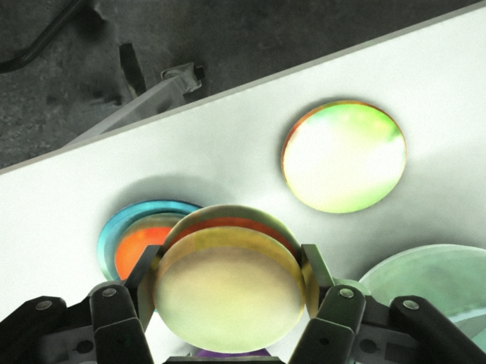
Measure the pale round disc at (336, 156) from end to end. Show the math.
Real size ≈ 7.1 cm
Opposite edges: (281, 156), (406, 156)
Apparent size = 406 - 281 = 125 px
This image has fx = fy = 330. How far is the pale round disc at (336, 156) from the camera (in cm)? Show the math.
Depth = focal length × real size / apparent size = 330 × 7.1 / 125 = 18.7 cm
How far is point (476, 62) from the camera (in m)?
0.177
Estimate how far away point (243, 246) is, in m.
0.123
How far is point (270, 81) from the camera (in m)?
0.183
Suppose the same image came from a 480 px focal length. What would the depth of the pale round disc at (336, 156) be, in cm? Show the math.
Depth = focal length × real size / apparent size = 480 × 7.1 / 125 = 27.3 cm
